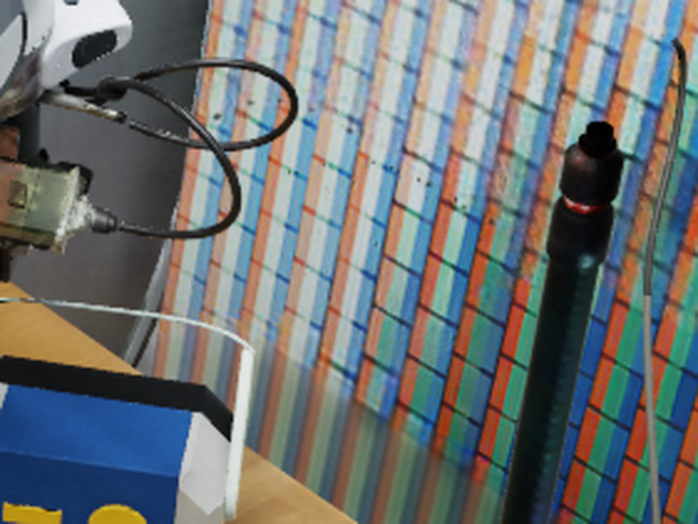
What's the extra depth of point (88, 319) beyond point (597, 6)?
51 cm
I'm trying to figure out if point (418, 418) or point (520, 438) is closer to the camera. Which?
point (520, 438)
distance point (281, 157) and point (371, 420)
22 cm
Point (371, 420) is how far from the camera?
220 cm
